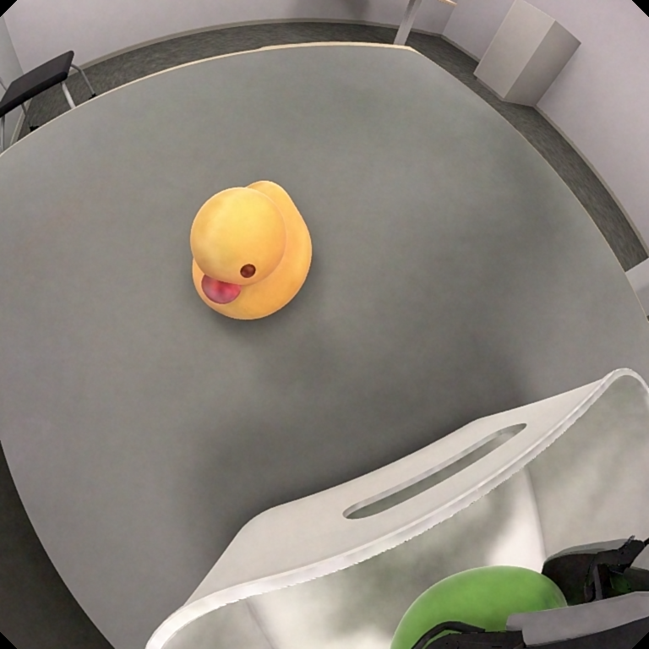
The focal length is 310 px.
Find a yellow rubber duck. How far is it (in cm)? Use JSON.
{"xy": [245, 225], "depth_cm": 9.9}
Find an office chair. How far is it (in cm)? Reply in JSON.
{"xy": [68, 97], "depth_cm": 77.2}
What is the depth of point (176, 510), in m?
0.116
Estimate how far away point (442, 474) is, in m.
0.142
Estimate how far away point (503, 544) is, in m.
0.131
